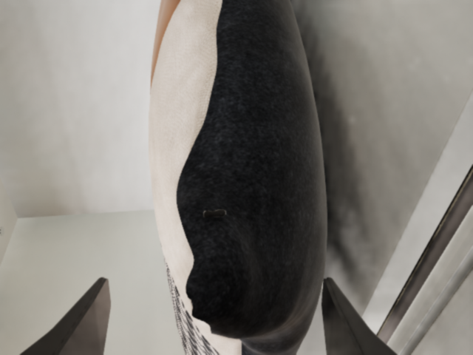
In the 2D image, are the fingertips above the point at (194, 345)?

yes

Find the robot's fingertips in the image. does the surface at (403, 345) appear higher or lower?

lower

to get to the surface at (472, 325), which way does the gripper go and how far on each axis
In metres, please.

right: 0.105, then down: 0.028, then forward: 0.018

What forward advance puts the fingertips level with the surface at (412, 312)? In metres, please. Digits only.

0.064

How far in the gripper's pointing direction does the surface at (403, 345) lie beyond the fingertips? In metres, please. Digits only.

0.062

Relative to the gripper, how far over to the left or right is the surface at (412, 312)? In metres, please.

right: 0.103

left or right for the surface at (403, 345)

right

